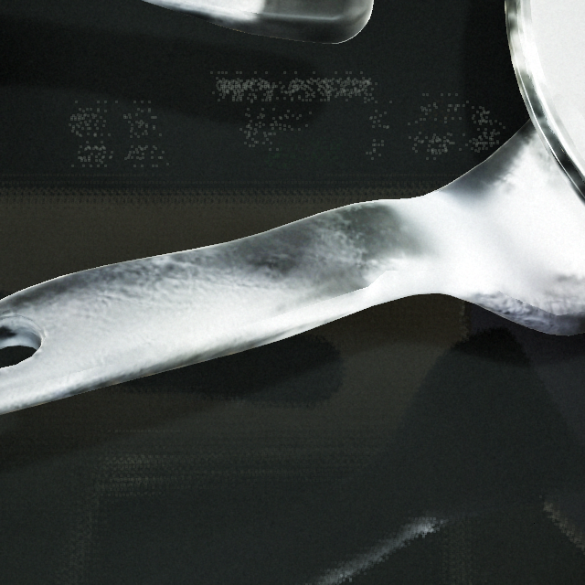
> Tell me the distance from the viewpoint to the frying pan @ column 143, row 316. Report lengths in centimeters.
~58.6 centimeters
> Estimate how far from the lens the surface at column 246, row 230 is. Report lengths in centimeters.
~72.3 centimeters
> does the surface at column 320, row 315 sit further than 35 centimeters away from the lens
yep
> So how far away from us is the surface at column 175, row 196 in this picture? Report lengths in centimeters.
~73.0 centimeters
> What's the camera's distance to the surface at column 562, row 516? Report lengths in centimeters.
~67.0 centimeters
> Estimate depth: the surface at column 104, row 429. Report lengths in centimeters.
~68.2 centimeters
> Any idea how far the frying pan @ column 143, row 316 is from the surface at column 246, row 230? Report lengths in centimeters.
~14.1 centimeters
